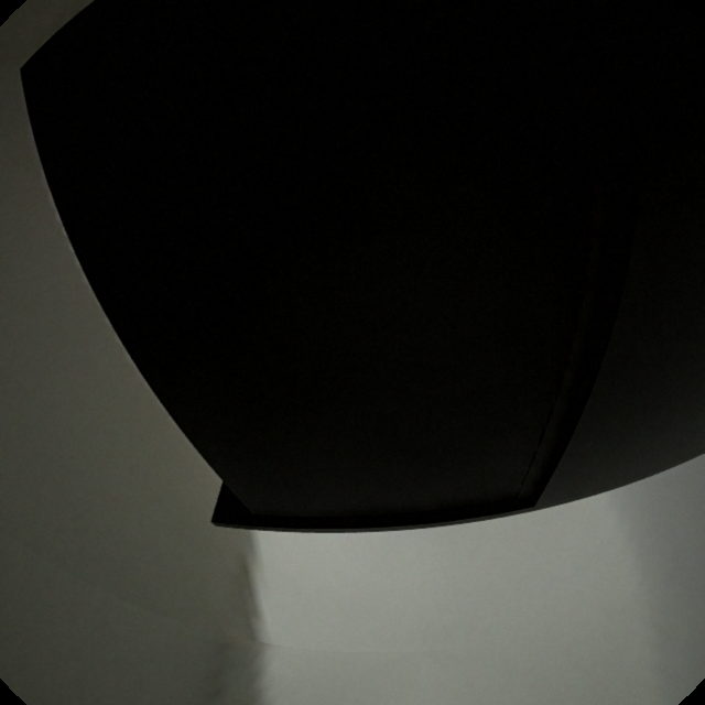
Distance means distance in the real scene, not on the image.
The direct distance between the point at x=531, y=325 and the point at x=315, y=83 works out to 31 in.
The camera sees the point at x=315, y=83 at a depth of 19 in.
For the point at x=256, y=13 versus the point at x=531, y=325, the deeper object is the point at x=531, y=325.
As far as I can tell, the point at x=295, y=396 is 40 in from the camera.
The point at x=602, y=140 lies at roughly 19 in from the camera.
The depth at the point at x=212, y=10 is 14 in.
The distance from the camera to the point at x=524, y=149 comes out to 21 in.
